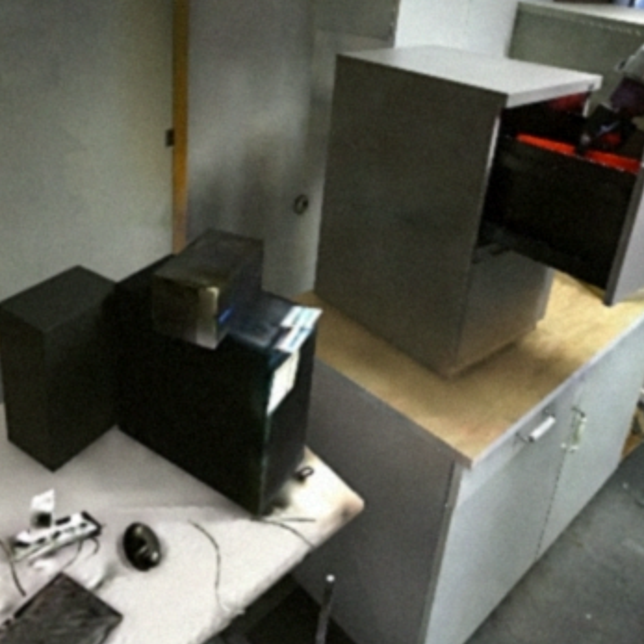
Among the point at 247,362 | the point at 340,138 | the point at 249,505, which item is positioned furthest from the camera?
the point at 340,138

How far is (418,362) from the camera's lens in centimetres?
164.9

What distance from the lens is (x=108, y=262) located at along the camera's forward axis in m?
1.67

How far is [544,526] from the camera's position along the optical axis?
2.15 meters

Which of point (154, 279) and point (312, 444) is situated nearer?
point (154, 279)

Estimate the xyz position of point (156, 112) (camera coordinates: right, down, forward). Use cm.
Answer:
(-42.8, -53.9, 156.2)

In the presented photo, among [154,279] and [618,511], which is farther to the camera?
[618,511]

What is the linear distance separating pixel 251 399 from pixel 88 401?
41.5cm

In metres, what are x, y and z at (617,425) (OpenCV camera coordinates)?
(0.937, 0.300, 2.363)

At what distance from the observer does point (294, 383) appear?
135.2 cm

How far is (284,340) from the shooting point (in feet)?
4.08

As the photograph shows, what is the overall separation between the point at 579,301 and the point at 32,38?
1.63 meters

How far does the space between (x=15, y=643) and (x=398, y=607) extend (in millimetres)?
922

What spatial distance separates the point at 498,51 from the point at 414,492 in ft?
4.88

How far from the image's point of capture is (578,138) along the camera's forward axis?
4.990 ft

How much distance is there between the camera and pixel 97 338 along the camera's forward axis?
1388 millimetres

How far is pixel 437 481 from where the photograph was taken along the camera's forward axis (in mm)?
1513

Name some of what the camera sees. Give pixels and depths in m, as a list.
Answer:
- black box (52, 344): 1.273 m
